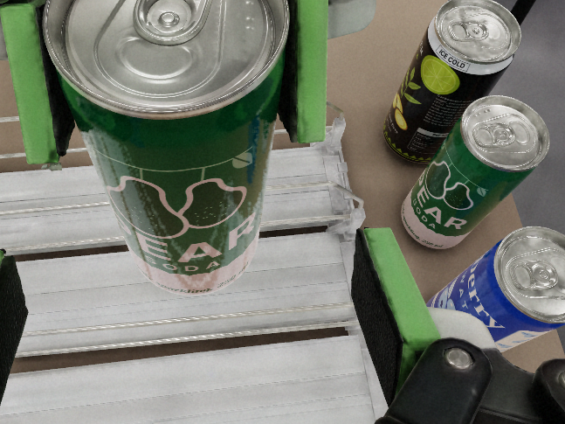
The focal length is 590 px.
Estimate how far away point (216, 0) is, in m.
0.129
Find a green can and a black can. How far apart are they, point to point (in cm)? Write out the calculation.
Green can: pixel (185, 93), depth ≈ 11.8 cm
Black can: pixel (441, 91), depth ≈ 39.2 cm
Offset across the image ≈ 15.2 cm
Depth offset = 39.2 − 11.8 = 27.4 cm
Total distance = √(offset across the image² + depth offset²) = √(15.2² + 27.4²) = 31.3 cm
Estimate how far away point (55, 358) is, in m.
0.405
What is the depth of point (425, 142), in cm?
44.5
